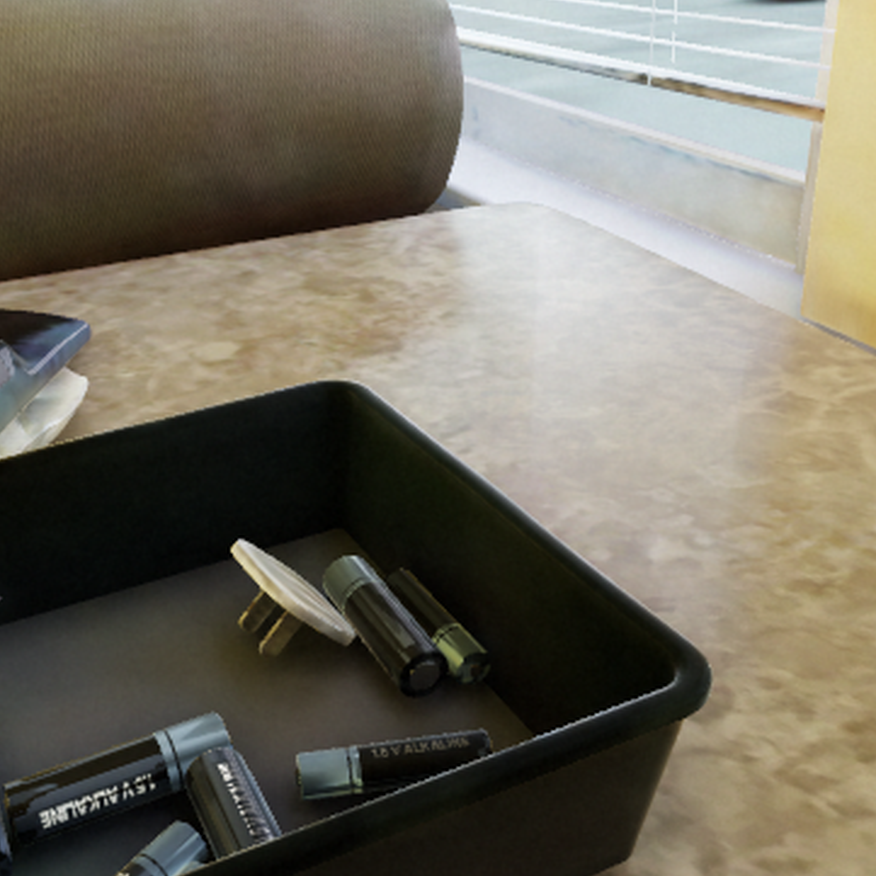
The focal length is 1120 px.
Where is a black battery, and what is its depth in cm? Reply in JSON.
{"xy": [47, 789], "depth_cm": 24.1}
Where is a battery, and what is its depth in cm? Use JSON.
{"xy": [408, 661], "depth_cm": 27.4}
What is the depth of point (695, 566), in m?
0.34
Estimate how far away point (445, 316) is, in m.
0.53
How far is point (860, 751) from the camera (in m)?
0.27
